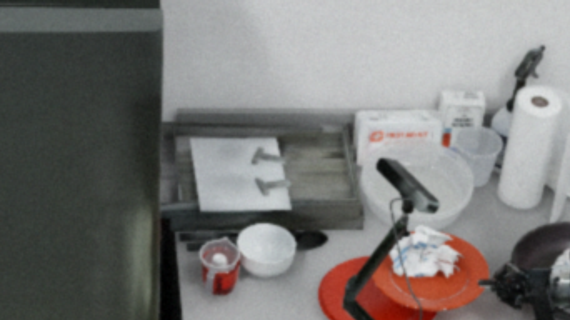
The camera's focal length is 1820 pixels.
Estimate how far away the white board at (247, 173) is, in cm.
417.8
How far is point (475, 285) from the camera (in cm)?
395.7
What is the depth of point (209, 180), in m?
4.144
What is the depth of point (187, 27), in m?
4.113
